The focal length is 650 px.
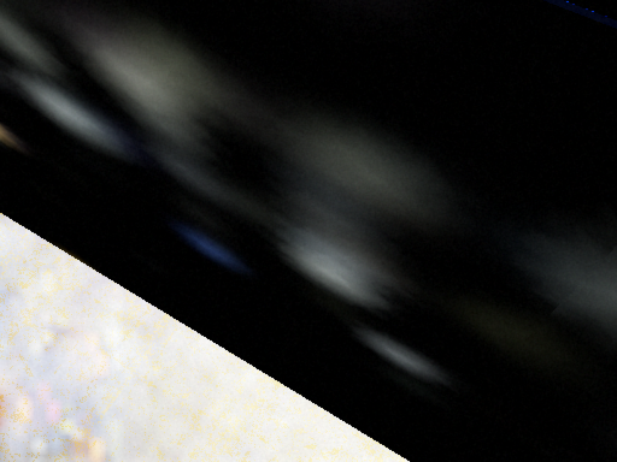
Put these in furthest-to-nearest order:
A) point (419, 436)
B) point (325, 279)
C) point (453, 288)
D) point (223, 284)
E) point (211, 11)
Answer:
point (419, 436)
point (223, 284)
point (325, 279)
point (453, 288)
point (211, 11)

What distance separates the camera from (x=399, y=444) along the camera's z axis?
1491mm

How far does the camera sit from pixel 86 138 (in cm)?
86.5

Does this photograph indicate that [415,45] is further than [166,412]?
No

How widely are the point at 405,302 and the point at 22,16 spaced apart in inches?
19.50

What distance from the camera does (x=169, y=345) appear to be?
176.1 centimetres

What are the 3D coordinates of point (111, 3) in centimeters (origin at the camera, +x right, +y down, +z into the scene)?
(-15.9, -18.5, 52.3)

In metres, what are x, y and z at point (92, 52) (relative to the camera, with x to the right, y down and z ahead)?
(-0.208, -0.172, 0.623)

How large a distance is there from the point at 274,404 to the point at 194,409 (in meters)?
0.21

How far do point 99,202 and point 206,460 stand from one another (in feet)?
2.65

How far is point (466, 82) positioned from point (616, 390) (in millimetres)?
386

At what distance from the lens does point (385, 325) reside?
82.5cm

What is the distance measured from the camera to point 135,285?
169.0cm

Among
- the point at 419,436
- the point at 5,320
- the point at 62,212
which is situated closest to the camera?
the point at 419,436

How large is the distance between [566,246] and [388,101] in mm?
162

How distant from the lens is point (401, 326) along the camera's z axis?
79.2cm

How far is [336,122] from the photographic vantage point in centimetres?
48.5

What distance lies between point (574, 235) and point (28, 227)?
177.4 centimetres

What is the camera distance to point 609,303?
48.7 cm

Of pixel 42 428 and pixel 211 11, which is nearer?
pixel 211 11

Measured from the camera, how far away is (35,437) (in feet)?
5.48

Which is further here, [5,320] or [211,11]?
[5,320]

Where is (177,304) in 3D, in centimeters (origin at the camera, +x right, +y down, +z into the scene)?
(-31.8, 18.0, 157.6)
